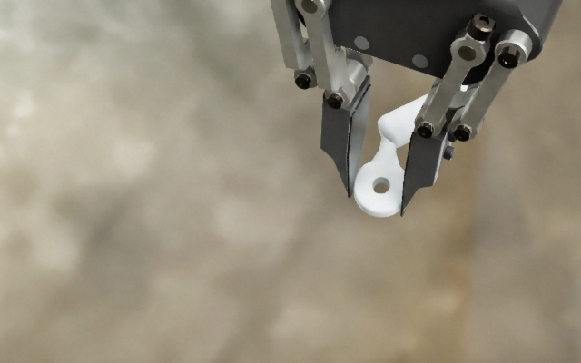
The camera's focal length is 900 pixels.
<question>What's the depth to the surface at <464, 121>? Reply in plain English.</question>
<answer>The camera sees the surface at <464, 121> at a depth of 0.293 m.</answer>
<question>How far away does the surface at <344, 118> sit from the point where this was shot? Reply in plain English.</question>
<answer>The distance from the camera to the surface at <344, 118> comes out to 0.330 m.</answer>
<question>What distance separates the surface at <425, 150> from the camera? Reply in plain English.</question>
<answer>The picture puts the surface at <425, 150> at a depth of 0.324 m.</answer>
<question>What's the camera's distance to the surface at <460, 20>? Reply in plain English.</question>
<answer>The picture puts the surface at <460, 20> at a depth of 0.272 m.</answer>
